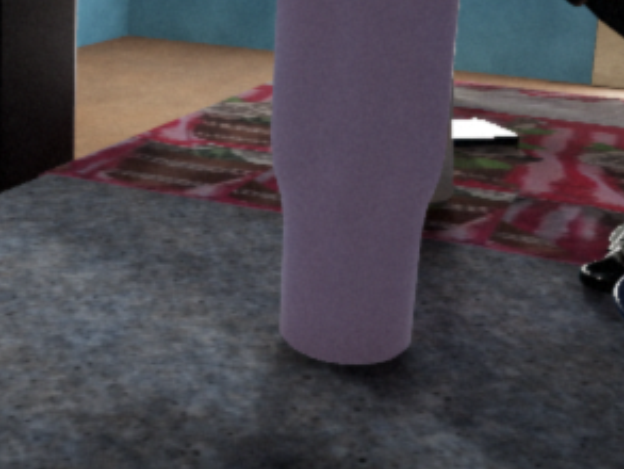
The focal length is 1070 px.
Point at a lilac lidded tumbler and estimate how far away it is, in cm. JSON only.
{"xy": [356, 278], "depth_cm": 51.6}
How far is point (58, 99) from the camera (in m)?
0.938
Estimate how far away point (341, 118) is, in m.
0.494
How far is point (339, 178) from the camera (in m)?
0.500
